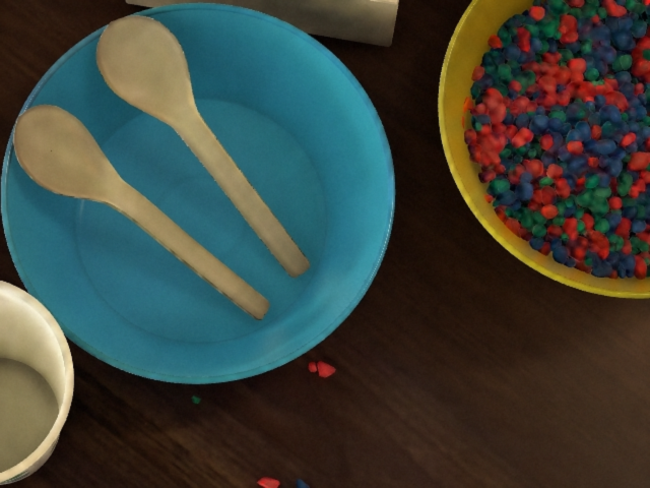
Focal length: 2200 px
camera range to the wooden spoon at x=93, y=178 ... 0.997 m
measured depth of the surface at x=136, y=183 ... 1.042 m
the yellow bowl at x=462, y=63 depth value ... 1.008 m
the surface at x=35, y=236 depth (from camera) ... 0.993 m
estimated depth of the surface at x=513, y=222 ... 1.003 m
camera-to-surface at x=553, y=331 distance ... 1.036 m
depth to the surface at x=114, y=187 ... 0.996 m
